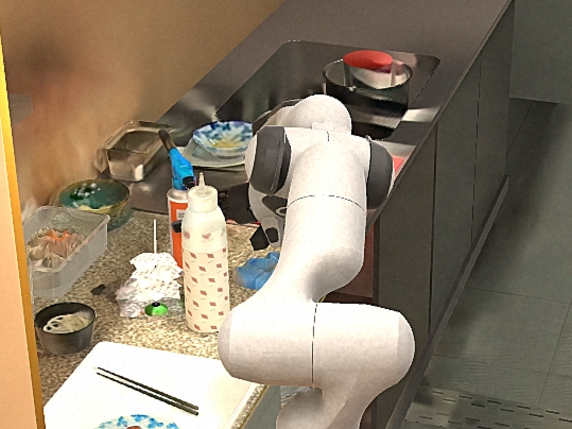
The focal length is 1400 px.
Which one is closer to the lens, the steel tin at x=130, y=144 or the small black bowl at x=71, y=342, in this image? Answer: small black bowl
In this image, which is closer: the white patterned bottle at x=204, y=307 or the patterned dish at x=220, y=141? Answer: white patterned bottle
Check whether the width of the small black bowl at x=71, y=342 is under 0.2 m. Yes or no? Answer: Yes.
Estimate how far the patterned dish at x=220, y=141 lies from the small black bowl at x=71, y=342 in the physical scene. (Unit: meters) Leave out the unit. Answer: 0.87
